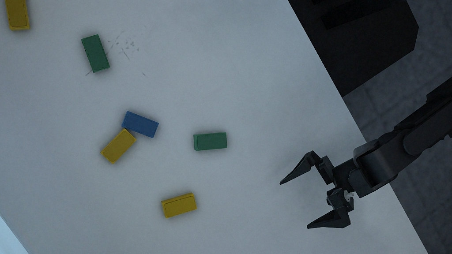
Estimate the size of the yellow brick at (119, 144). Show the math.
Actual size ≈ 6.3 cm
Endpoints: (106, 158), (130, 134)
Size in pixels = √((130 − 106)² + (158 − 134)²) = 34 px
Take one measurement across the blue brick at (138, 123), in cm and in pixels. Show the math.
Actual size ≈ 6.4 cm
Endpoints: (124, 118), (156, 130)
Size in pixels = √((156 − 124)² + (130 − 118)²) = 34 px
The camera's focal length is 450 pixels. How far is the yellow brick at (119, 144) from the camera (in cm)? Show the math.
Depth = focal length × actual size / size in pixels = 450 × 6.3 / 34 = 83.4 cm
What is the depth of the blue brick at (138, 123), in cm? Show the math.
Depth = focal length × actual size / size in pixels = 450 × 6.4 / 34 = 84.7 cm
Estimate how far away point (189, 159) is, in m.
0.90
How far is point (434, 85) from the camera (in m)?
1.97
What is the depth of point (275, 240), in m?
0.96
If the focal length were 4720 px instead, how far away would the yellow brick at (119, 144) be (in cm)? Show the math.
Depth = focal length × actual size / size in pixels = 4720 × 6.3 / 34 = 874.6 cm
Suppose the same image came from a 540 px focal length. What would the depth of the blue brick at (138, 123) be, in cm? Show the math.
Depth = focal length × actual size / size in pixels = 540 × 6.4 / 34 = 101.6 cm
